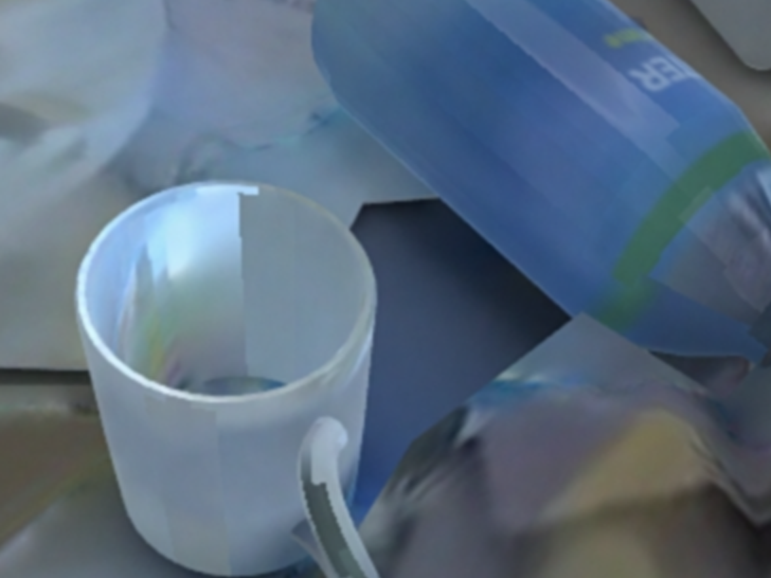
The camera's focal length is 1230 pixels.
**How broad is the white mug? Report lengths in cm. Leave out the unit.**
6.9

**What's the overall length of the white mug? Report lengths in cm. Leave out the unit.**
11.3

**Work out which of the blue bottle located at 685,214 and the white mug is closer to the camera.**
white mug

